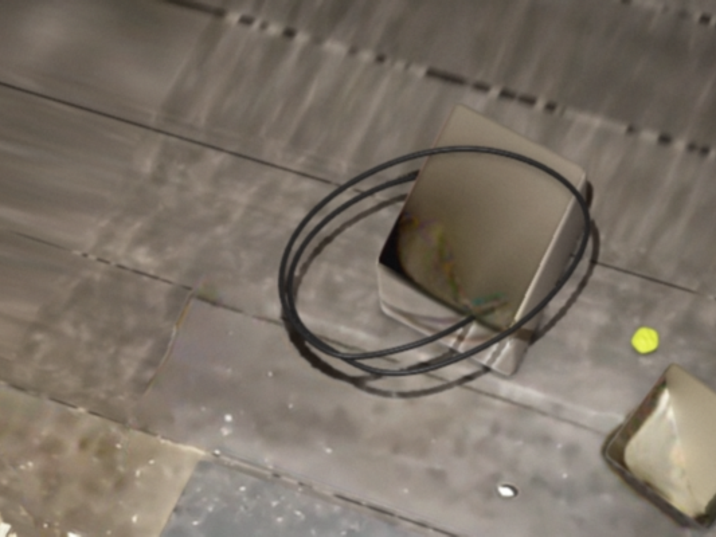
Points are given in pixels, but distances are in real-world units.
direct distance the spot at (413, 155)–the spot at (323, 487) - 0.36 metres
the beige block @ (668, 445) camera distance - 2.28 metres
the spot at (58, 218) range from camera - 2.52 metres
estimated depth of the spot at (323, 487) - 2.31 metres
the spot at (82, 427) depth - 2.37 metres
